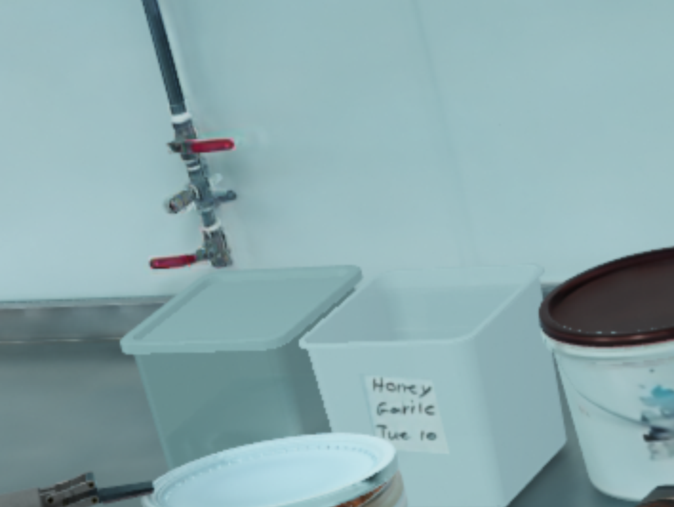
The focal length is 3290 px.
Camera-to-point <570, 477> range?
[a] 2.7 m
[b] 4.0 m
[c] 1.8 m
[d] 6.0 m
[b]

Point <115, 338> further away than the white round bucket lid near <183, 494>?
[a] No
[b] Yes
[b]

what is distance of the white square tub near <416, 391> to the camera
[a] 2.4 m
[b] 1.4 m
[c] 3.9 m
[c]

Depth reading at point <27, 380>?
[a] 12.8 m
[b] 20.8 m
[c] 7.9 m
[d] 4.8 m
[d]

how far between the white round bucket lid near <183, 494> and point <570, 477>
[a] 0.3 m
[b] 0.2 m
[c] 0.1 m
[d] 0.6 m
[d]

